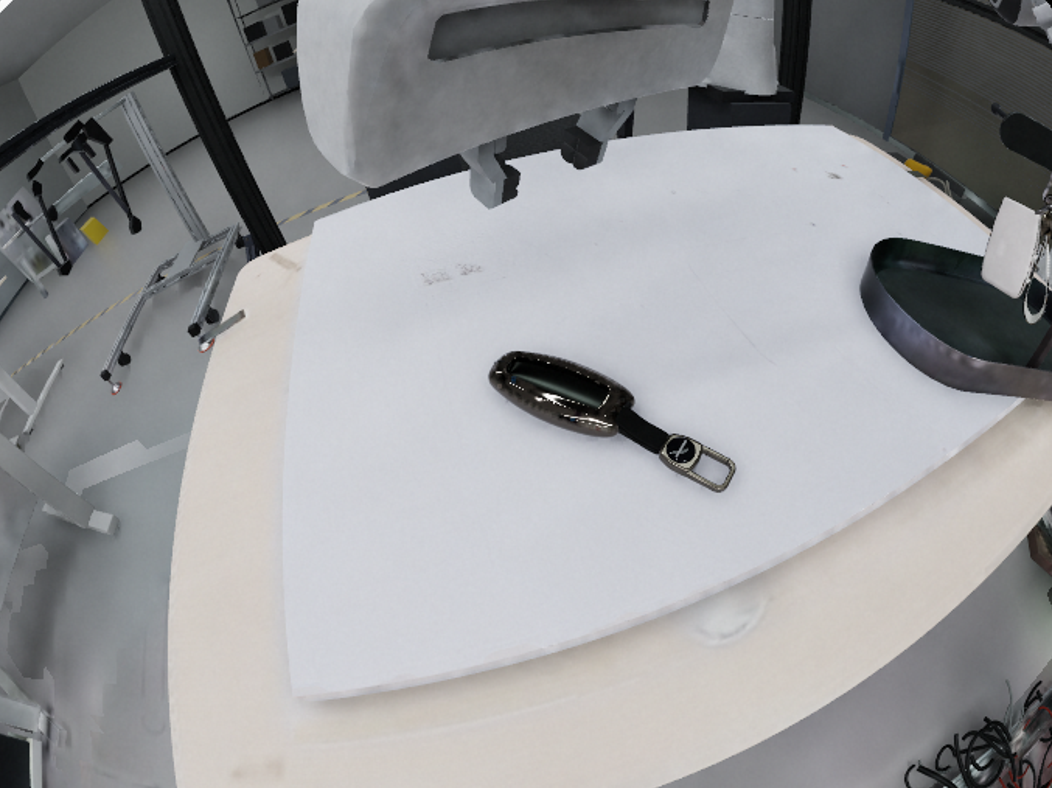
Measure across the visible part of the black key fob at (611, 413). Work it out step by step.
Actual size ≈ 15.1 cm
Edges: (494, 364), (734, 464)
Size in pixels = √((734 − 494)² + (464 − 364)²) = 260 px
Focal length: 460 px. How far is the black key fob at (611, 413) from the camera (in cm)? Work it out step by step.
Depth = focal length × actual size ÷ size in pixels = 460 × 15.1 ÷ 260 = 26.7 cm
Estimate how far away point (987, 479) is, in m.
0.204
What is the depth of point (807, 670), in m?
0.177
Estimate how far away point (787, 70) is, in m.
1.203
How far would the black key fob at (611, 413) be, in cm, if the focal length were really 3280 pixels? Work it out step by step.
Depth = focal length × actual size ÷ size in pixels = 3280 × 15.1 ÷ 260 = 190.5 cm
